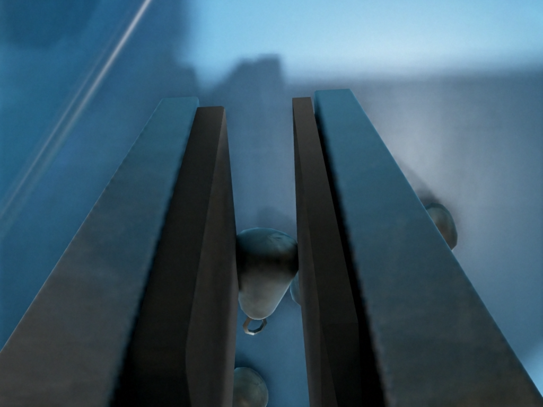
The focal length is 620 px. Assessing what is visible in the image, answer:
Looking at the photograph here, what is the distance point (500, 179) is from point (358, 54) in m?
0.033

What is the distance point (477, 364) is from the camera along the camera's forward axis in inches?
1.19

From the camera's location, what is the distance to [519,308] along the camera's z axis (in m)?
0.113

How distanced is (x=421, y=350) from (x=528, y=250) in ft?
0.291

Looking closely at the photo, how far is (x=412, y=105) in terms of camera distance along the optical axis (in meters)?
0.107

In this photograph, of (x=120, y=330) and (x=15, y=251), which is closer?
(x=120, y=330)

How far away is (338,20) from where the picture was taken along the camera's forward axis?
104 millimetres

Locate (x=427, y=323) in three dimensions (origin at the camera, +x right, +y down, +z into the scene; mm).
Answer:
(8, 6, 33)

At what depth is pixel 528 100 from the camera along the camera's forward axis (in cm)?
10.6

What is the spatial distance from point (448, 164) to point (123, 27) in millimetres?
61

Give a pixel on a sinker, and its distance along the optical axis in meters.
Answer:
(268,257), 0.072 meters

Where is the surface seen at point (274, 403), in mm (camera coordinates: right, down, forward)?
(1, 38, 117)

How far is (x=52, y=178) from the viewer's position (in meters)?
0.110

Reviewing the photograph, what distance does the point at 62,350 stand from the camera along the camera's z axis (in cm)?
3.3

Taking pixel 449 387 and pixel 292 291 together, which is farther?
pixel 292 291

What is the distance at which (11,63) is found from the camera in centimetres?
9.1

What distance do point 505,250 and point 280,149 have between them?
44 mm

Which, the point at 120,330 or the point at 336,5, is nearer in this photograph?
the point at 120,330
